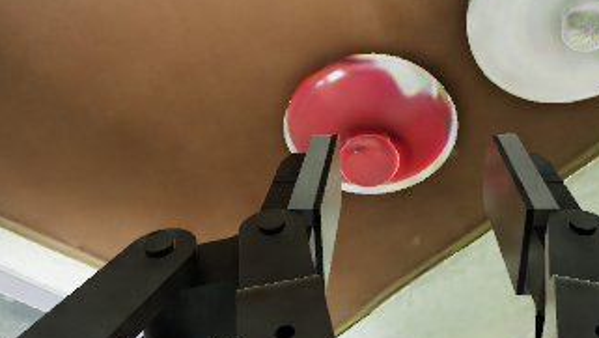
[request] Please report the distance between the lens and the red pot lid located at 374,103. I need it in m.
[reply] It's roughly 0.213 m from the lens.
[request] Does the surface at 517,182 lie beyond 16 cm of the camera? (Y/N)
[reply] N
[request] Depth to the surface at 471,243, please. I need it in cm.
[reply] I'd estimate 29.2 cm.
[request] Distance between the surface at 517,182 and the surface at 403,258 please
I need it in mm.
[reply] Somewhere around 207 mm.
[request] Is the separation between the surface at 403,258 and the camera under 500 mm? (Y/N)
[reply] Y
